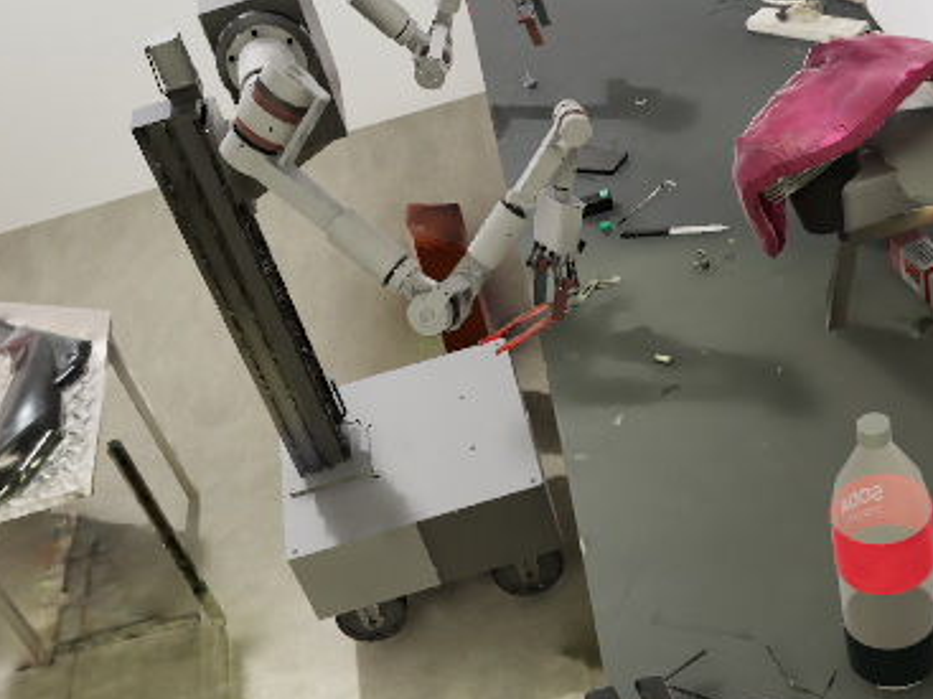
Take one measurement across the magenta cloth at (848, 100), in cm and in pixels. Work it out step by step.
Actual size ≈ 32.3 cm
Edges: (740, 203), (916, 38)
Size in the image = √((916 - 740)² + (203 - 38)²) = 241 px
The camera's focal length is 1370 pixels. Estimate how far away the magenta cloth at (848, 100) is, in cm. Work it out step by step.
Depth = focal length · actual size / size in the image = 1370 · 32.3 / 241 = 183.6 cm
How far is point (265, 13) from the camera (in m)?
2.21
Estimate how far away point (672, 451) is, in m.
2.02
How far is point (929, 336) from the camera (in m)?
2.08
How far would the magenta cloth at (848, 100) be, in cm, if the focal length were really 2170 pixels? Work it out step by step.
Depth = focal length · actual size / size in the image = 2170 · 32.3 / 241 = 290.8 cm
